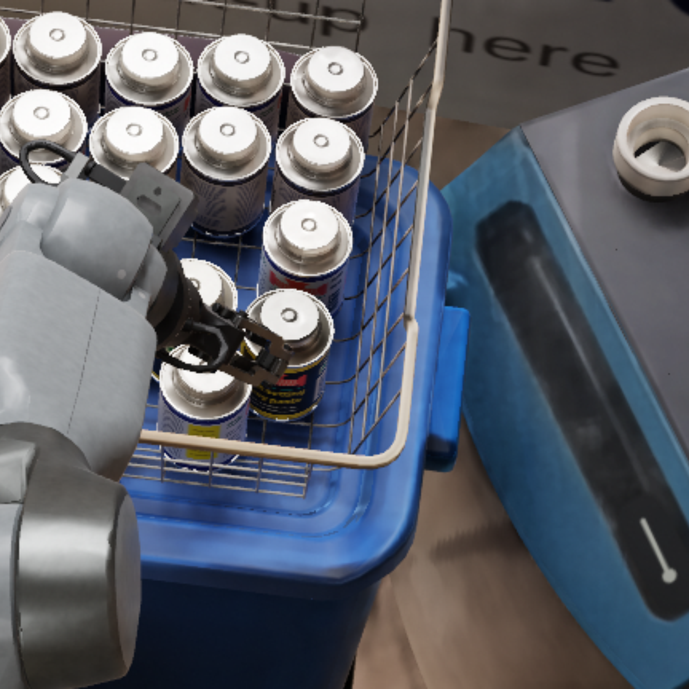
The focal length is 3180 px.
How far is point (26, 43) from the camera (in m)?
2.404
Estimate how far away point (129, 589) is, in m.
1.522
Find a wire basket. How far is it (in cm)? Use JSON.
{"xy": [412, 324], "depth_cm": 224.5}
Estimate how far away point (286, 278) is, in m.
2.345
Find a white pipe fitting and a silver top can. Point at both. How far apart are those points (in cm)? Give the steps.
White pipe fitting: pixel (688, 155), depth ~ 250.5 cm
Silver top can: pixel (236, 171), depth ~ 237.4 cm
Difference in the image plane ~ 34.6 cm
Depth difference = 250.5 - 237.4 = 13.1 cm
Straight-line distance = sqrt(difference in the image plane**2 + depth difference**2) = sqrt(34.6**2 + 13.1**2) = 37.0 cm
